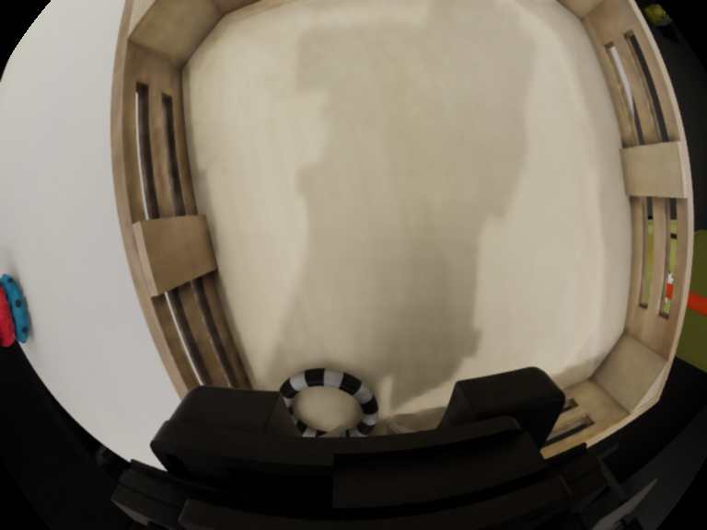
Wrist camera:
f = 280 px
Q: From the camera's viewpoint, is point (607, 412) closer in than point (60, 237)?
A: yes
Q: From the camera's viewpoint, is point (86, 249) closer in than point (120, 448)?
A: yes
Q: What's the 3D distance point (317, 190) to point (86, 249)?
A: It's about 19.6 cm.
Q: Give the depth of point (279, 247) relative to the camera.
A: Estimated at 13.3 cm.
